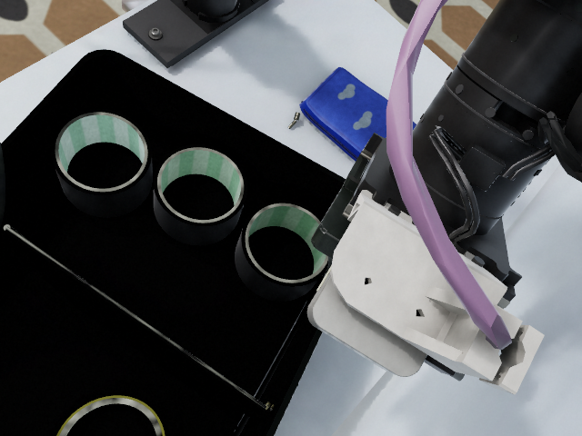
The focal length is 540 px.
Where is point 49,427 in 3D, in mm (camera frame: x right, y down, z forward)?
(-197, 171, 445)

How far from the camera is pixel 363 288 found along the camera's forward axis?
0.180 meters

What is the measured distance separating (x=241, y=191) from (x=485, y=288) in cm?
35.4

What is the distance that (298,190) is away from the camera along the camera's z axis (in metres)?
0.534

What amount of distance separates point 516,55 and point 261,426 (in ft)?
1.099

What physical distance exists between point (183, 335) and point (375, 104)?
34.3cm

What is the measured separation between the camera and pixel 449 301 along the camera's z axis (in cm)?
17.3

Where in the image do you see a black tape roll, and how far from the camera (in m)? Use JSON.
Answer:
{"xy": [182, 231], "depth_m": 0.507}

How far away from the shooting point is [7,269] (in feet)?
1.601

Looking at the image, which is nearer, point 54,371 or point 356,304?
point 356,304

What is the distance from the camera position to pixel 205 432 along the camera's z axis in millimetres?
469

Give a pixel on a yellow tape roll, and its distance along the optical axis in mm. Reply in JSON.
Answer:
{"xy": [148, 413], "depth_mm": 448}

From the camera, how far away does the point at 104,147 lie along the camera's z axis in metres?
0.555

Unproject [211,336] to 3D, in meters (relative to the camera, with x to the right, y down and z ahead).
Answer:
(-0.074, 0.110, 0.503)

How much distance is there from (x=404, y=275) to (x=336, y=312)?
0.026 meters

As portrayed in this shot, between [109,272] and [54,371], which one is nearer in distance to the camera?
[54,371]

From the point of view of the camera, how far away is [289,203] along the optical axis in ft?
1.714

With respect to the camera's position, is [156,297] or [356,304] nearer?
[356,304]

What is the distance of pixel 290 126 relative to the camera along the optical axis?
0.627 metres
